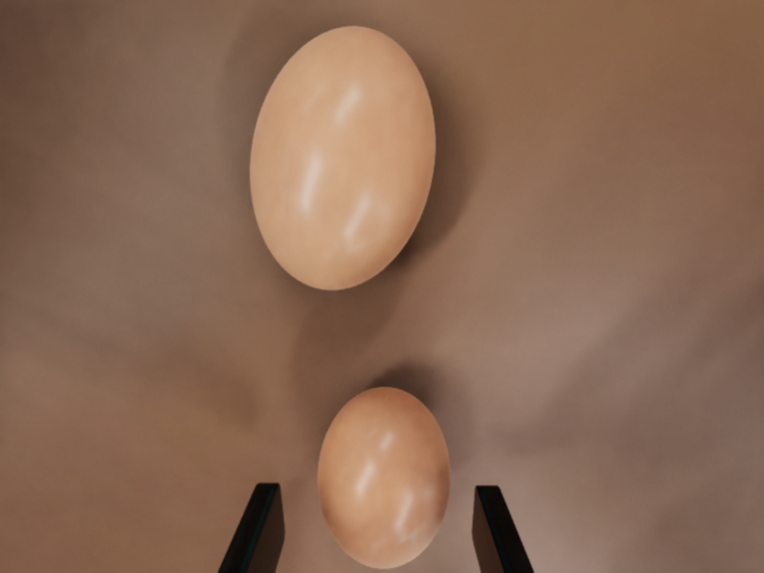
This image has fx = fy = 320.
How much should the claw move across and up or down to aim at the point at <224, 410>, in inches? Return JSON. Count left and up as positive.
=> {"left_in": 2.4, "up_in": 0.6}
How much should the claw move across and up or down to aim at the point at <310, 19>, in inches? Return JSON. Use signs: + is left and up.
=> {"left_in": 0.7, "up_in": 5.6}
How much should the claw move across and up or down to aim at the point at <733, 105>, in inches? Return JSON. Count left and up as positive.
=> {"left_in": -4.2, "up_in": 4.8}
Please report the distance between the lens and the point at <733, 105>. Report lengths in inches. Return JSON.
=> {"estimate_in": 3.7}
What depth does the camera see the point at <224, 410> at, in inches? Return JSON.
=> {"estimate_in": 4.9}
